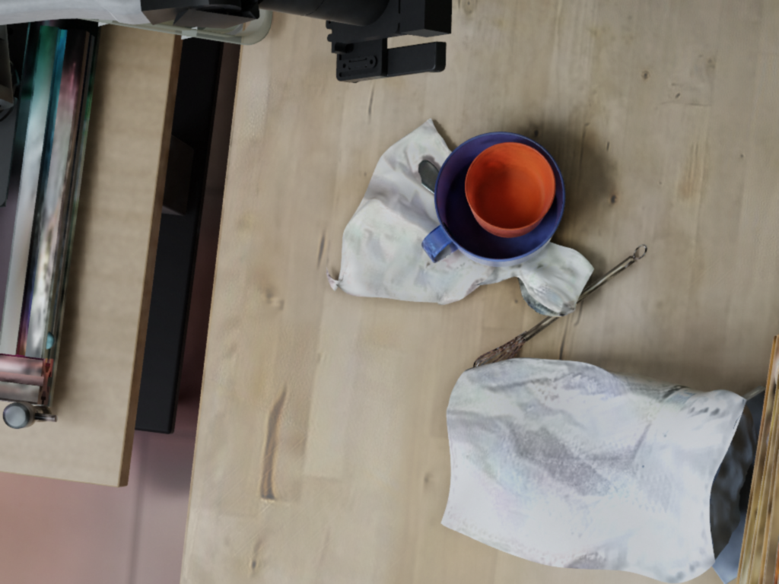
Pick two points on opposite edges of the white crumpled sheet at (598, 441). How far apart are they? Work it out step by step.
Actual size ≈ 16.1 cm
Opposite edges: (574, 568), (612, 371)
Apparent size = √((612 − 574)² + (568 − 371)²) = 201 px
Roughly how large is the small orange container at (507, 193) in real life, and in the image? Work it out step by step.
Actual size ≈ 7.6 cm
Opposite edges: (476, 221), (543, 155)
Apparent size = √((543 − 476)² + (221 − 155)²) = 94 px
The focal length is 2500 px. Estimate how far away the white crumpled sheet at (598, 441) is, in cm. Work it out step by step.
Distance from the camera = focal length × actual size / apparent size = 2500 × 16.1 / 201 = 200.2 cm
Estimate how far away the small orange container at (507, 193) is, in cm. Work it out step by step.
Distance from the camera = focal length × actual size / apparent size = 2500 × 7.6 / 94 = 202.1 cm
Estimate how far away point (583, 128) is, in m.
2.078
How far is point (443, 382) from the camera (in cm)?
207.7
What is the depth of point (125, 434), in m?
2.152
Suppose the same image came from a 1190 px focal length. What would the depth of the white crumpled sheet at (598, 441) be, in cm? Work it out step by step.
Distance from the camera = focal length × actual size / apparent size = 1190 × 16.1 / 201 = 95.3 cm
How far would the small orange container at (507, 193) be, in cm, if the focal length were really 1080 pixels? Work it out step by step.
Distance from the camera = focal length × actual size / apparent size = 1080 × 7.6 / 94 = 87.3 cm
